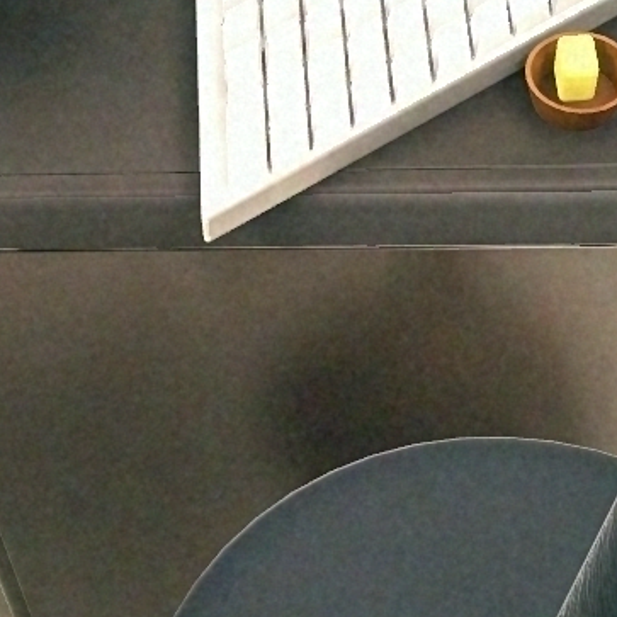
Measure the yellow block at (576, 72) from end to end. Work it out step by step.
Actual size ≈ 2.6 cm
Edges: (576, 35), (576, 101)
Size in the image = 101 - 35 = 66 px
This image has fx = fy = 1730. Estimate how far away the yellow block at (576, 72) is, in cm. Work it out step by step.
Distance from the camera = focal length × actual size / size in the image = 1730 × 2.6 / 66 = 68.2 cm
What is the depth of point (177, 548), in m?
0.95
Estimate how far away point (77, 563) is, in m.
0.97
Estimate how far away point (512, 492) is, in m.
0.64
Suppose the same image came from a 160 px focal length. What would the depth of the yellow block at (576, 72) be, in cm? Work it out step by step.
Distance from the camera = focal length × actual size / size in the image = 160 × 2.6 / 66 = 6.3 cm
